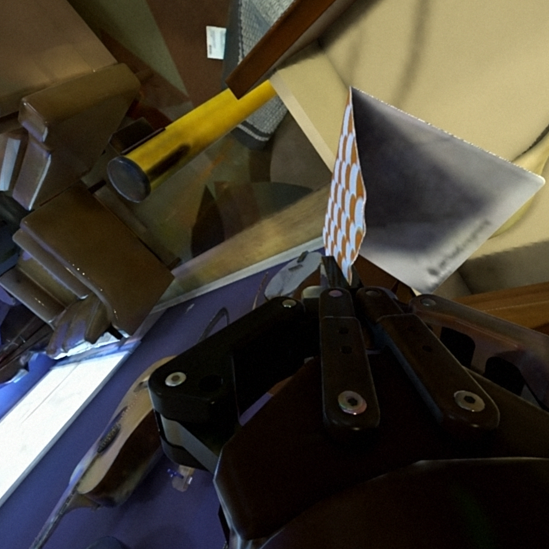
Relative to the camera, the folded card at <425, 201> sits at a depth of 134 mm.
The actual distance between the folded card at <425, 201> and the guitar at <133, 448> is close to 1163 mm.
As the crow flies, the yellow post at <138, 170> to point <430, 102> is 356 mm.
Between the guitar at <133, 448> and the yellow post at <138, 170>, the one that lies farther from the camera is the guitar.
The depth of point <72, 49> is 1254 mm.
